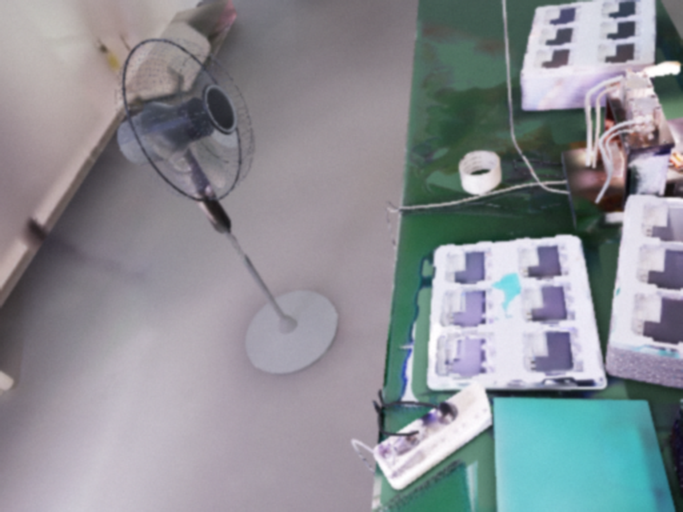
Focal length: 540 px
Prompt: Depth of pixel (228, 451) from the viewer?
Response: approx. 73.4 inches

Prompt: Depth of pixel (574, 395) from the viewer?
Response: approx. 34.2 inches

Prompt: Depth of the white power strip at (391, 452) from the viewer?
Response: approx. 33.2 inches

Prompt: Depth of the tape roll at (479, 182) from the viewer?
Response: approx. 47.2 inches

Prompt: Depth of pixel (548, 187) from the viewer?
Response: approx. 46.4 inches

